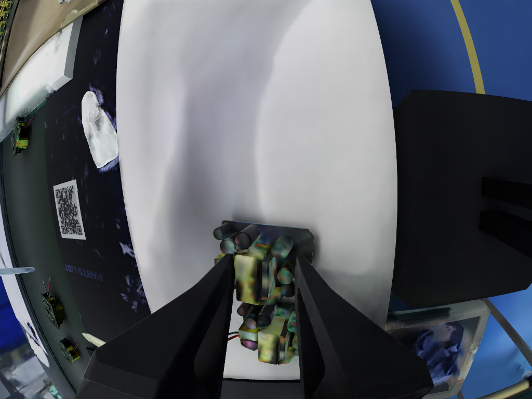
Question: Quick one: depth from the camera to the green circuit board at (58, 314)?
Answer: 229 millimeters

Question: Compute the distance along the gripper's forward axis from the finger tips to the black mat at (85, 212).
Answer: 66 millimeters

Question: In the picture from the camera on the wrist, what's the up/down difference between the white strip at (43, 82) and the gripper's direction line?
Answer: up 109 millimeters

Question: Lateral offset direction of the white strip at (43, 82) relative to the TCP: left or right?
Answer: left

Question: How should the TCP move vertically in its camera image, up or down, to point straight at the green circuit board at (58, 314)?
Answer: down

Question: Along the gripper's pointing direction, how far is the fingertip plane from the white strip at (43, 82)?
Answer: 118 millimeters

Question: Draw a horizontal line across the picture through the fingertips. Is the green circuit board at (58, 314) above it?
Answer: no

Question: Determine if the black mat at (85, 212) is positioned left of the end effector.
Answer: yes

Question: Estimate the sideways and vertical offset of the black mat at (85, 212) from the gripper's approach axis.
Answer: left 163 millimeters, then down 18 millimeters

